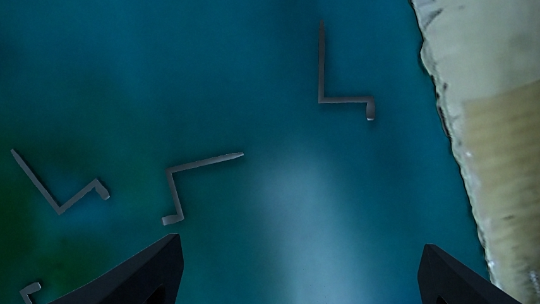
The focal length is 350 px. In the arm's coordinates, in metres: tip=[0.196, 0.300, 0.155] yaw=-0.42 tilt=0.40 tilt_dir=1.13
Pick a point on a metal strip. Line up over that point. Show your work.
Metal strip: at (321, 47)
Going straight down, the gripper lands at: (299, 199)
Offset right in the image ≈ 0.008 m
Offset up in the image ≈ 0.079 m
Image right, in the arm's axes = (cos(yaw), sin(yaw)) = (cos(-0.42), sin(-0.42)) = (0.913, -0.408)
Image up, in the arm's axes = (-sin(yaw), cos(yaw)) = (0.408, 0.913)
Move = offset right × image right + offset up × image up = 0.008 × (0.913, -0.408) + 0.079 × (0.408, 0.913) = (0.040, 0.069) m
New position = tip + move = (0.196, 0.300) + (0.040, 0.069) = (0.236, 0.369) m
Length of the move = √(0.040² + 0.069²) = 0.080 m
Lined up before the move (within 0.02 m)? 0.080 ≥ 0.02, so no
